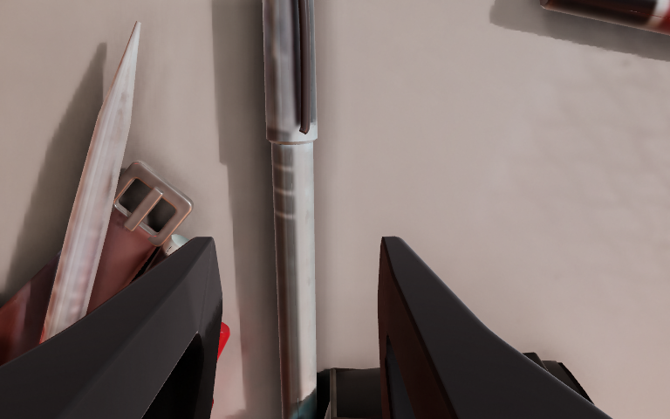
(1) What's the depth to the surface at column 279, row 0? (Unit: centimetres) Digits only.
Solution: 11.8
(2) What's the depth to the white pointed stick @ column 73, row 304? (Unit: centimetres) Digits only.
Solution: 13.0
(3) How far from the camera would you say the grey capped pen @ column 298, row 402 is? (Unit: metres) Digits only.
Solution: 0.143
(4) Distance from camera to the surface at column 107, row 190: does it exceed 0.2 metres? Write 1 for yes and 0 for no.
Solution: 0
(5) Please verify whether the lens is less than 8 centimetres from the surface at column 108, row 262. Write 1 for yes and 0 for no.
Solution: 0
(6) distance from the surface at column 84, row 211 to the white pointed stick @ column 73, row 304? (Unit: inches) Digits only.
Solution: 0.8
